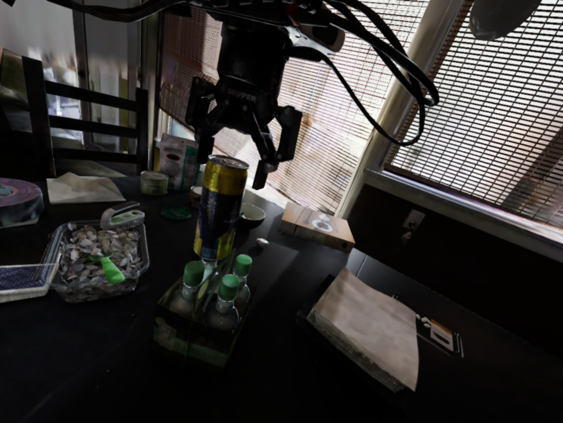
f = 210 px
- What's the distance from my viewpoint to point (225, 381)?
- 325 mm
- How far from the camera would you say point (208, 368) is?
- 311 mm
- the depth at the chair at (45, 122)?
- 868 mm
